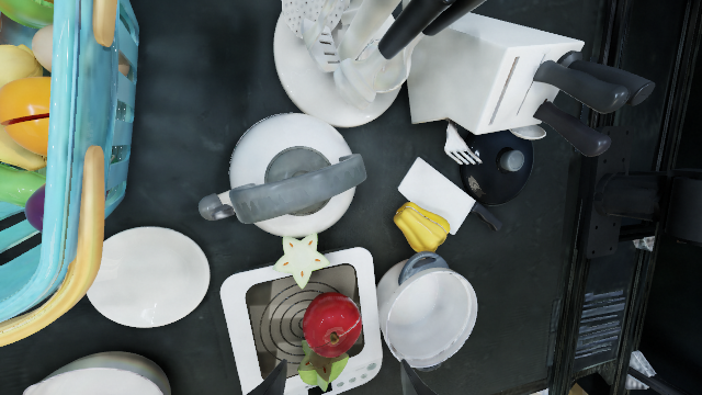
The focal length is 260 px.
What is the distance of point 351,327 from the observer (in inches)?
8.86

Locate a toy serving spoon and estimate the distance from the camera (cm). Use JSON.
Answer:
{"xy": [357, 78], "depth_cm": 20.7}

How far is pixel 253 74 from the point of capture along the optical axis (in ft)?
0.82

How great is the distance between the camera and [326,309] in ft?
0.73

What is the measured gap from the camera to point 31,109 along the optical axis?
0.17 m

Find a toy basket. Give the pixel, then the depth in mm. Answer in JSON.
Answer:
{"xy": [102, 91], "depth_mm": 131}

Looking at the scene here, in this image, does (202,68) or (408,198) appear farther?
(408,198)

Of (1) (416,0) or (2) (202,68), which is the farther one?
(2) (202,68)

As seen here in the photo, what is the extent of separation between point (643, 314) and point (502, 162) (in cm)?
45.3

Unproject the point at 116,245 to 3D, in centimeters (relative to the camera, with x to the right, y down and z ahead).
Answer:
(-21.1, 4.3, 23.2)

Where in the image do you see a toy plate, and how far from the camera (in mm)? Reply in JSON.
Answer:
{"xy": [123, 292], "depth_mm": 244}

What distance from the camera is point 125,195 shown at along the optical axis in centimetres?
23.6

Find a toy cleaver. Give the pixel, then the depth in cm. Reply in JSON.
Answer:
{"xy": [436, 185], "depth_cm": 32.1}

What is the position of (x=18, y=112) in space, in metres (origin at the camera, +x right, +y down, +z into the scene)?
(-0.212, -0.054, 0.164)

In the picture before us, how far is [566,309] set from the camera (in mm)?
427

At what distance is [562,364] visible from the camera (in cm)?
43.2

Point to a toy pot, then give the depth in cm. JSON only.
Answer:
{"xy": [431, 326], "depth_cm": 33.8}

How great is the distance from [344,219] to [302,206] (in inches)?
5.59

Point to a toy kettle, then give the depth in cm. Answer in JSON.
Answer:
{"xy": [283, 198], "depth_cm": 15.7}

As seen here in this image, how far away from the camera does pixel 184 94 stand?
23.7 centimetres

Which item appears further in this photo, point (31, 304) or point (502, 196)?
point (502, 196)

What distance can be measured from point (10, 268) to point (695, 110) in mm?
859

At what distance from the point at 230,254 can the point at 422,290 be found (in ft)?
0.79
